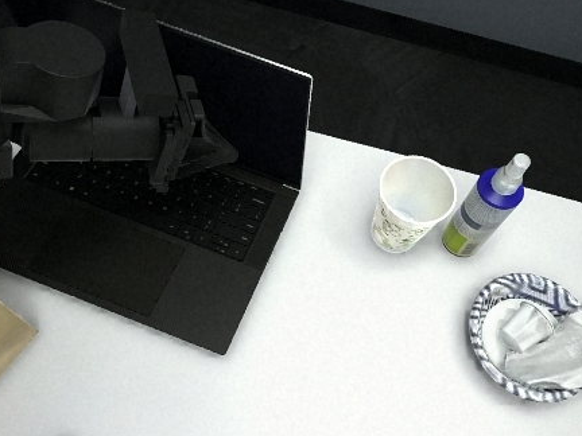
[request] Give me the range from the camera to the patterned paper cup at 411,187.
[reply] 67.0 centimetres.
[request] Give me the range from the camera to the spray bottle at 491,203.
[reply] 57.6 centimetres.
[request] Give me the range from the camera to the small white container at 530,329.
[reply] 60.9 centimetres.
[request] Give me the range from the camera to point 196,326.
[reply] 62.3 centimetres.
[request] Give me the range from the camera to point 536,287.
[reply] 64.8 centimetres.
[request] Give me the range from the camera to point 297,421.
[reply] 59.5 centimetres.
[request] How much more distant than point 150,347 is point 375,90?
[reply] 109.0 centimetres.
